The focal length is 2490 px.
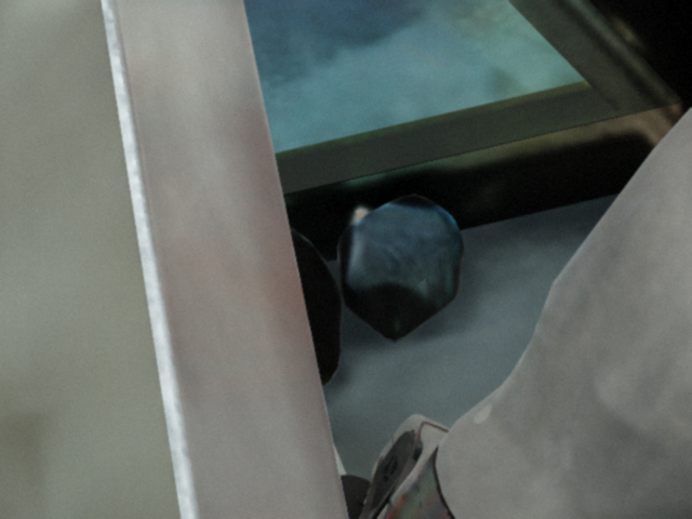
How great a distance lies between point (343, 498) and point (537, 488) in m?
0.088

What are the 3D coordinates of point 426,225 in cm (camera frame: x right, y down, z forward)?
(3.1, -1.3, 95.2)

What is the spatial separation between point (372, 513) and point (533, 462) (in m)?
0.093

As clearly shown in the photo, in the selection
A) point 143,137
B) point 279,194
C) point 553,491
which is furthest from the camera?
point 553,491

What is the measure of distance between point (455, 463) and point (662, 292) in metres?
0.063

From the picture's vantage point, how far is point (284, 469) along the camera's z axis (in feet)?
1.289

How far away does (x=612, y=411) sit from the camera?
0.477 metres

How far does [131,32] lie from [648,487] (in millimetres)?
138

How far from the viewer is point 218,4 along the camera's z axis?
467 mm

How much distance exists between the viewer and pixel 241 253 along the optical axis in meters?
0.418

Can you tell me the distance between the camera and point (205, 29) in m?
0.453

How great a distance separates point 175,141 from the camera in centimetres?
41.3

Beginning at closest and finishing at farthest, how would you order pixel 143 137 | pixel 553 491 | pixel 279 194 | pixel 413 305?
pixel 143 137 < pixel 279 194 < pixel 553 491 < pixel 413 305

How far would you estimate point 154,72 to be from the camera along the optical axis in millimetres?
417

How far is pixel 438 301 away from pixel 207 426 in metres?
0.589

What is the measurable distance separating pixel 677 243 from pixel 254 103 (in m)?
0.085

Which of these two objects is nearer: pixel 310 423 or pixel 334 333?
pixel 310 423

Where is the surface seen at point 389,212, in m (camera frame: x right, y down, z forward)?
(0.017, -0.018, 0.954)

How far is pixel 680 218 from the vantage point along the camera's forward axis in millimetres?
474

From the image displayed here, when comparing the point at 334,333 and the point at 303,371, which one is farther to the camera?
the point at 334,333

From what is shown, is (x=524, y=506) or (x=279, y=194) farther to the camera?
(x=524, y=506)

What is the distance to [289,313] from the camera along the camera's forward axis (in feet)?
1.402

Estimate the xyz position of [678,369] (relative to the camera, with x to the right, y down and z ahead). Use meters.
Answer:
(0.063, 0.021, 0.469)
